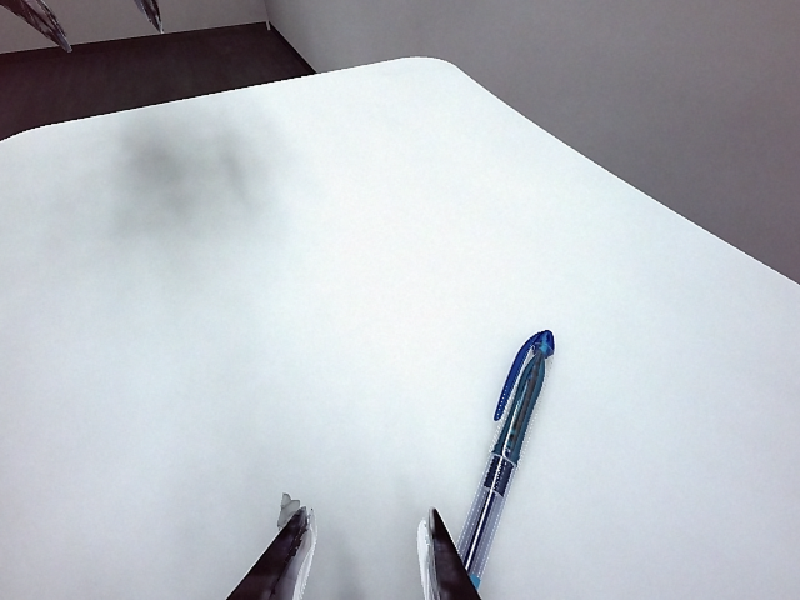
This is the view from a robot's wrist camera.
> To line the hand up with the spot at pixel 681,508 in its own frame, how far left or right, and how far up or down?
The alignment correction needed for the spot at pixel 681,508 in gripper coordinates is 0.112 m to the right and 0.029 m down.
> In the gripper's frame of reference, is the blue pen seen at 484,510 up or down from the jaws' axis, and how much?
The up/down move of the end effector in its own frame that lines it up with the blue pen seen at 484,510 is 0.021 m down.
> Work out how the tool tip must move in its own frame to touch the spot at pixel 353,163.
In gripper coordinates, the offset from the fingertips to the spot at pixel 353,163 is 0.030 m to the left, 0.111 m up and 0.221 m forward.
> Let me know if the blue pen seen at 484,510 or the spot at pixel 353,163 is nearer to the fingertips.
Closest is the blue pen seen at 484,510.
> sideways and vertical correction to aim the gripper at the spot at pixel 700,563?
About 0.110 m to the right and 0.039 m down.
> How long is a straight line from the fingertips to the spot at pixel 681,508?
roughly 0.120 m
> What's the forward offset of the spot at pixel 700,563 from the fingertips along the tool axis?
The spot at pixel 700,563: 0.020 m.
